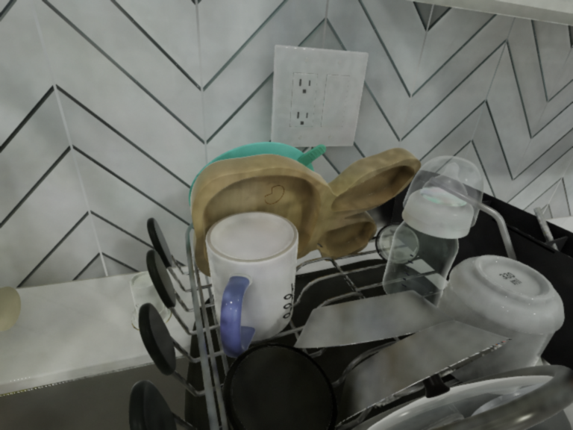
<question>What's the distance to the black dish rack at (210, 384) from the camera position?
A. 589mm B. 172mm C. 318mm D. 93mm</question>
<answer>B</answer>
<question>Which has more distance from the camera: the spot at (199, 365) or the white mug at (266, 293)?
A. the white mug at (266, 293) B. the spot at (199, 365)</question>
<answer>B</answer>
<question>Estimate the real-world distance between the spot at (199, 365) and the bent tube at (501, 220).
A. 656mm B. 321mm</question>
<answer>B</answer>
